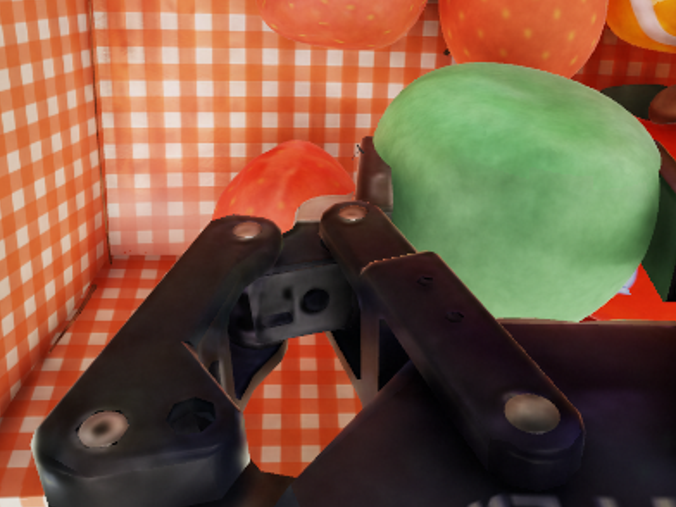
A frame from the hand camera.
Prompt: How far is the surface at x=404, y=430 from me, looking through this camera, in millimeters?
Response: It's roughly 87 millimeters from the lens.

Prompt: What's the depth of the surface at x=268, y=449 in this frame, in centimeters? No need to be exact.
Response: Somewhere near 20 centimeters.

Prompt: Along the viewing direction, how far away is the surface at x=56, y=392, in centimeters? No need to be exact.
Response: About 21 centimeters.

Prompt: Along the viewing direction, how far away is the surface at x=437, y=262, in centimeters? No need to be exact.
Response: Maybe 11 centimeters.

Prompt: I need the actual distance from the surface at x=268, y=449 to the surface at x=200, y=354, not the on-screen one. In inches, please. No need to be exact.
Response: Around 4 inches, point to point.

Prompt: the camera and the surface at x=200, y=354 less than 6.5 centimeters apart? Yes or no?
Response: No

